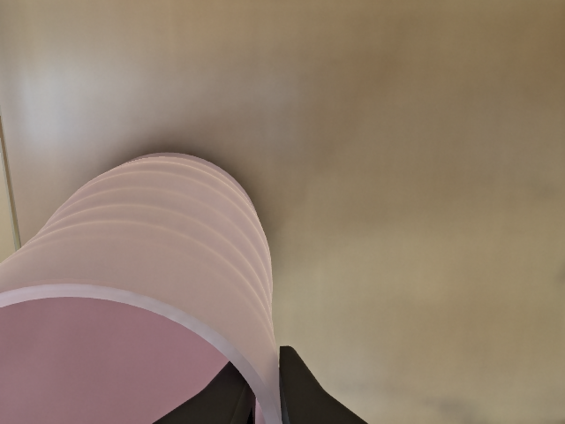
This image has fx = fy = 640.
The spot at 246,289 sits 5.7 inches from the camera.
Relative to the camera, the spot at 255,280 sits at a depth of 6.2 inches.
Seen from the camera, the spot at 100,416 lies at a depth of 7.1 inches.
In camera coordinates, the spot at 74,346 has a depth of 7.6 inches.
